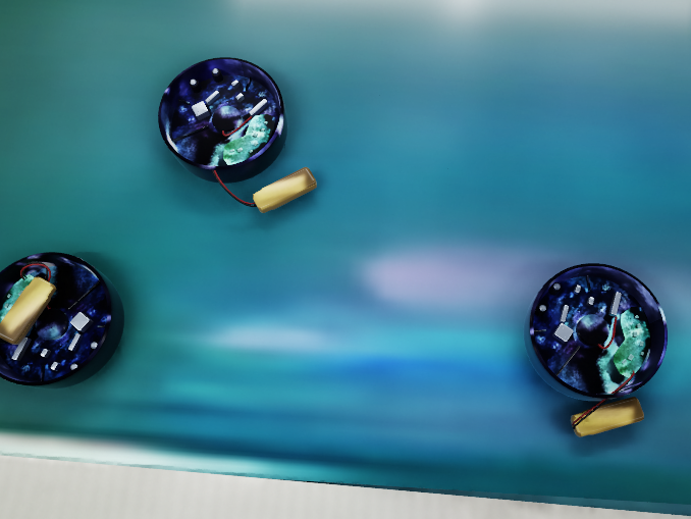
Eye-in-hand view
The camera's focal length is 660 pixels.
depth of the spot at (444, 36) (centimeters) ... 33.0
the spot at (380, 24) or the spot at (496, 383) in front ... spot at (496, 383)
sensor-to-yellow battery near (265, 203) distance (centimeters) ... 29.9
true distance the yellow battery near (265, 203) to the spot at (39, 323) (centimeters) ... 10.8
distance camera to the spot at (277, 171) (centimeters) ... 31.3
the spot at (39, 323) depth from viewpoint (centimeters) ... 28.8
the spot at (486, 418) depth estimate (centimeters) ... 27.3
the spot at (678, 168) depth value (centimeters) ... 30.1
